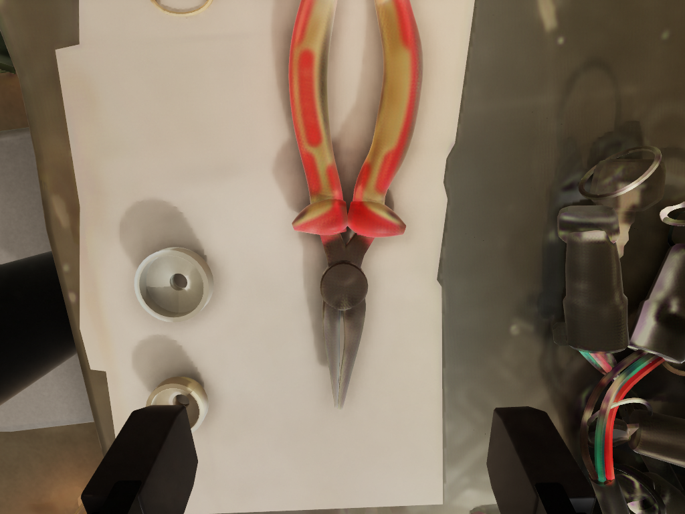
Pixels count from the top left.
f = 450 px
Current distance from fingertips to the round cap located at <160, 280>? Answer in millimetres. Leave out the unit. 126
Determine how far the end effector tips are from the red handled pliers located at <407, 55>. Answer in millimetres. Leave out the unit. 131
What's the left-right separation from the fingertips to point <164, 45>? Answer in millimetres. Leave out the unit. Positive means right. -68
TCP to point <102, 98>, side/vertical/depth components? Answer in millimetres. Leave out the unit. Count right and down and forward as positive. -93, -49, 123
